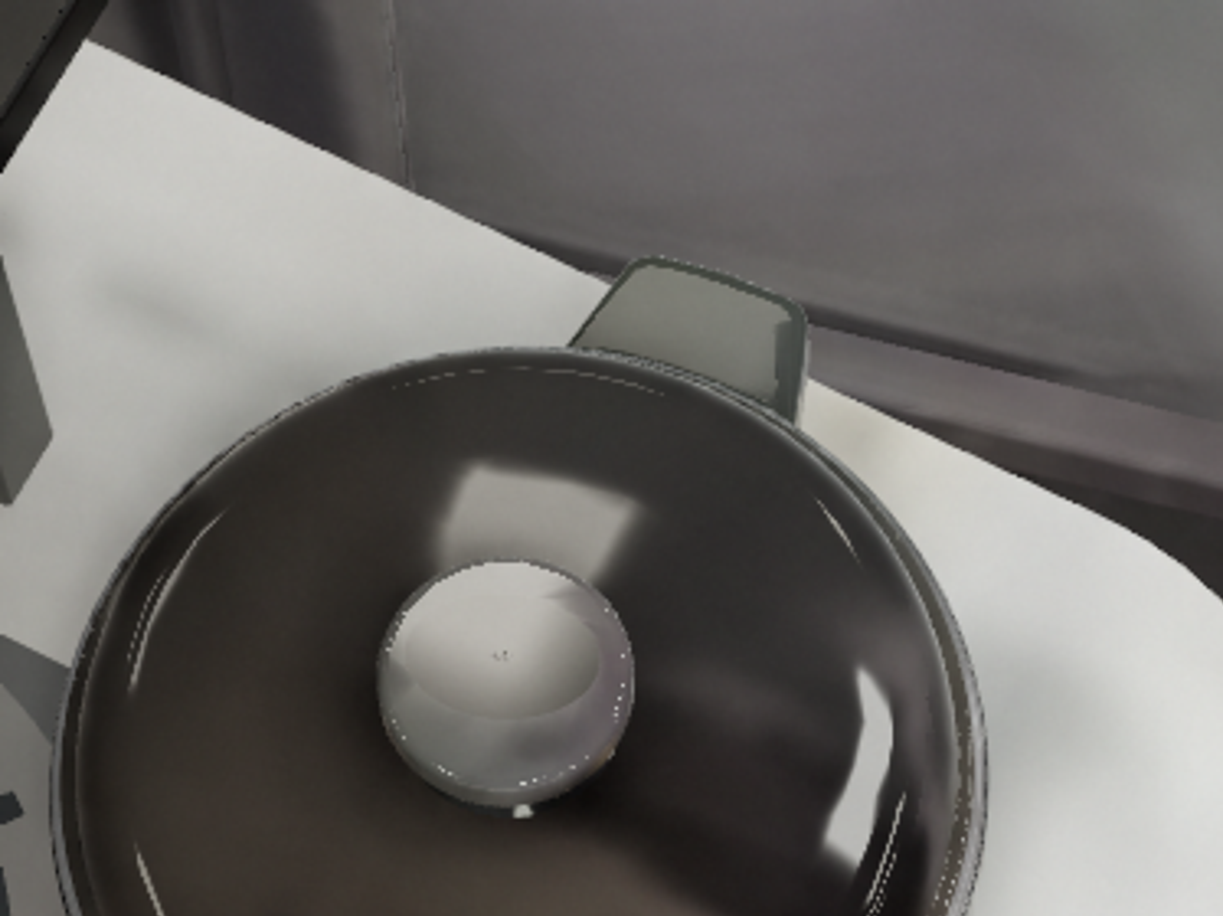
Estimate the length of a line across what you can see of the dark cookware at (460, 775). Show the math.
True size ≈ 11.9 cm
Endpoints: (58, 775), (973, 775)
Apparent size = 973 − 58 = 915 px
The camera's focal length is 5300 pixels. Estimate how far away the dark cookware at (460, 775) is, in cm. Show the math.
Distance from the camera = focal length × true size / apparent size = 5300 × 11.9 / 915 = 68.9 cm
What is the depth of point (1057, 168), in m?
1.41
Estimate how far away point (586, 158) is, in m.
1.48
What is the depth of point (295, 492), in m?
0.70
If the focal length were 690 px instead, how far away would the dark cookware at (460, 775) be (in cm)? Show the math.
Distance from the camera = focal length × true size / apparent size = 690 × 11.9 / 915 = 9.0 cm
